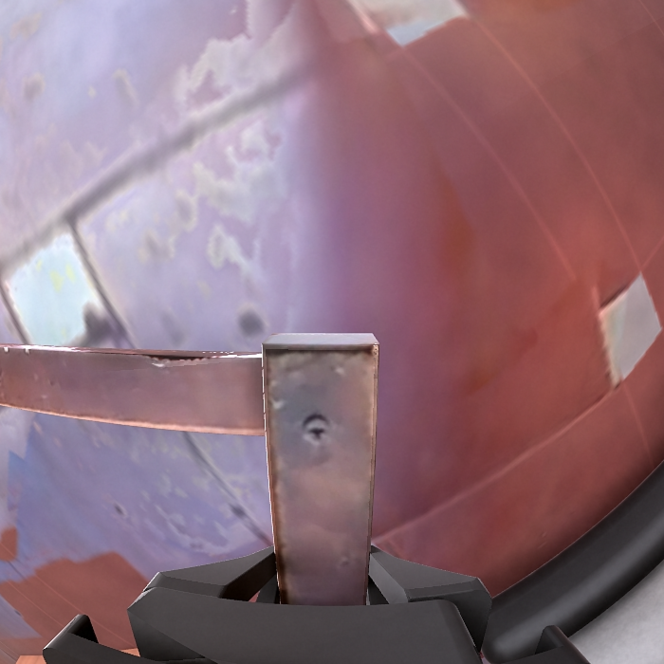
Need to know if pixel (x=507, y=641) is further from the camera than pixel (x=290, y=396).
Answer: yes
Tell me how far into the scene pixel (x=366, y=431) sits, measured from the camera.
Answer: 11.0 centimeters
Of pixel (x=371, y=564) and pixel (x=488, y=616), which is a longer way from the camera?
Answer: pixel (x=371, y=564)
Can you tell if pixel (x=327, y=531) is more than 5.3 centimeters away from the camera?
Answer: yes
How far away from the viewer does pixel (x=253, y=562) sit?
Answer: 9.8 centimeters
